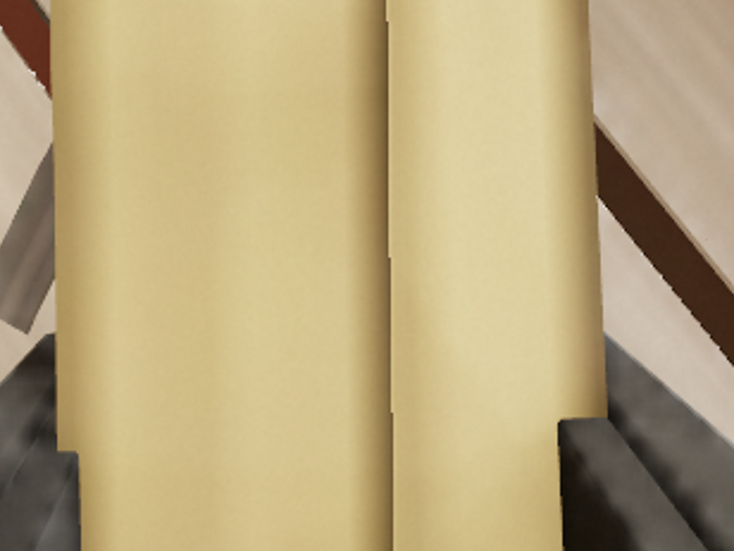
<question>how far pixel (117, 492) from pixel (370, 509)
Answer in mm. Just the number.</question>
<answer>15</answer>
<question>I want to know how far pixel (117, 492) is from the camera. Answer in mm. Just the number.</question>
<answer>50</answer>
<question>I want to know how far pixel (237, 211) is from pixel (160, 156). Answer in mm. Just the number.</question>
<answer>6</answer>
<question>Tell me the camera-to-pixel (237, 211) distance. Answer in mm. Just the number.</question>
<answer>53</answer>
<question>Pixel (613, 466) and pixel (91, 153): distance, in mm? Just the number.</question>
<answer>35</answer>
